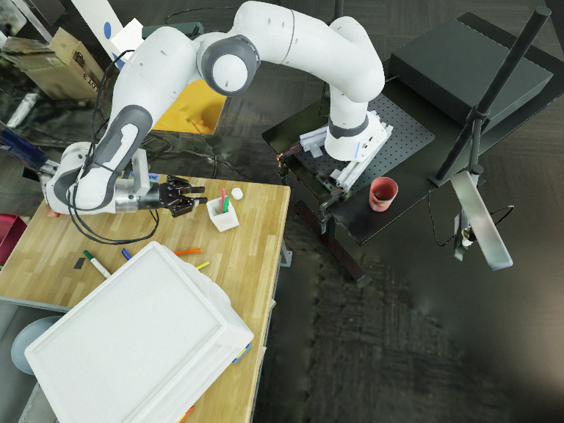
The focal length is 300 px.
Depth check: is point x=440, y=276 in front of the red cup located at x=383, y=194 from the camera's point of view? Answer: no
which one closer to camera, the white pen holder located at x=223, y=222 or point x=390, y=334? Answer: the white pen holder located at x=223, y=222
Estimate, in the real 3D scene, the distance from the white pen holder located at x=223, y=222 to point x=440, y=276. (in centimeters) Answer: 126.2 cm
